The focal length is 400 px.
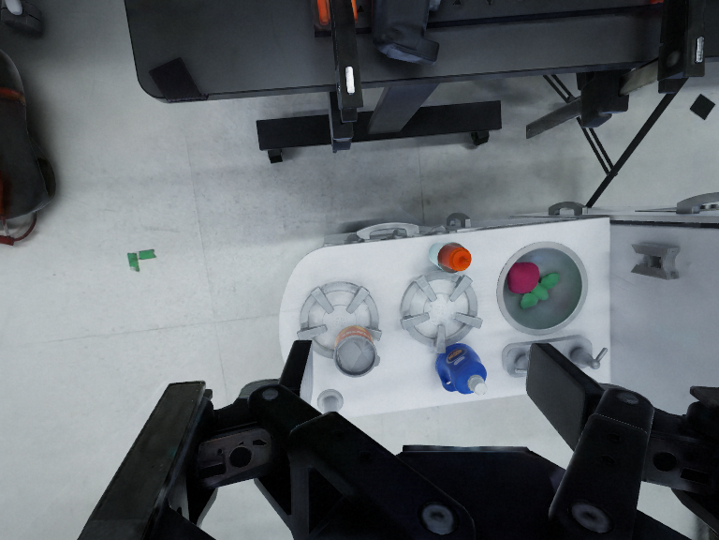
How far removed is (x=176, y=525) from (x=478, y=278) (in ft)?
2.146

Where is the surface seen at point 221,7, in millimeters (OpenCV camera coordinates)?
(-106, -201, 304)

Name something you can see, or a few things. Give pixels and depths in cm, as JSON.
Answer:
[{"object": "gray sink bowl", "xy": [550, 313], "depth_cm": 72.8}, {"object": "blue bottle", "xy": [447, 365], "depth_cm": 63.8}, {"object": "pink toy", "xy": [531, 287], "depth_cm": 70.8}]

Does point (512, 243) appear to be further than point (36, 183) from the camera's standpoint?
No

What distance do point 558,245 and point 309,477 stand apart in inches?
27.26

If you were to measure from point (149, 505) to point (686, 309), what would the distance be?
2.263 feet

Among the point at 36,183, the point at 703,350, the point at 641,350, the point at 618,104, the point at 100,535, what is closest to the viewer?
the point at 100,535

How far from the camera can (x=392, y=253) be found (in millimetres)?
657

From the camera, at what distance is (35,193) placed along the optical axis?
918 mm

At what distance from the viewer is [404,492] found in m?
0.070

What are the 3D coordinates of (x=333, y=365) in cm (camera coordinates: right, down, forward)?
(-4.4, 16.2, 67.7)

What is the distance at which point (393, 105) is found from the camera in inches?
27.97

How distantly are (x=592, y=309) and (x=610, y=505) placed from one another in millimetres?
735

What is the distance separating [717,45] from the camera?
0.340 meters

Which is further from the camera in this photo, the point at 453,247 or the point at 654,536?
the point at 453,247

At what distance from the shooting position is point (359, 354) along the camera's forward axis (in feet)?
1.977

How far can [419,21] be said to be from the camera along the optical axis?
283mm

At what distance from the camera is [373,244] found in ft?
2.140
